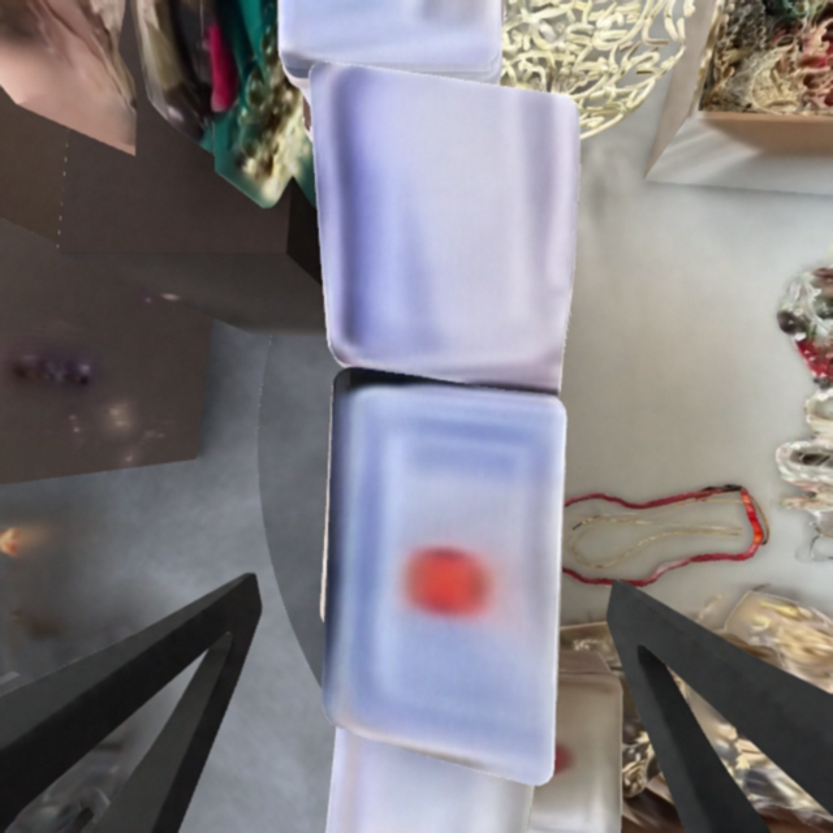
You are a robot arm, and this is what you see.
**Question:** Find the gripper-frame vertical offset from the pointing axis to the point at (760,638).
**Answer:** down 7.1 inches

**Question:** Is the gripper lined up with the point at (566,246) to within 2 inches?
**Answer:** no

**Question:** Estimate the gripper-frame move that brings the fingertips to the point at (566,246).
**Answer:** right 1.5 inches, then up 3.7 inches, then forward 1.5 inches

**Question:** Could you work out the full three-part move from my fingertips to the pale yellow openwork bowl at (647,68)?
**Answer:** right 6.7 inches, then up 10.1 inches, then forward 11.6 inches

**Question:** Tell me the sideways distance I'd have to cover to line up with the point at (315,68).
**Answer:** left 1.6 inches

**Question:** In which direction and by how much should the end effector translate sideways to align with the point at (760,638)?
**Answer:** right 10.5 inches

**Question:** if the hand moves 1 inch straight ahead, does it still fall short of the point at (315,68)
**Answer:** yes

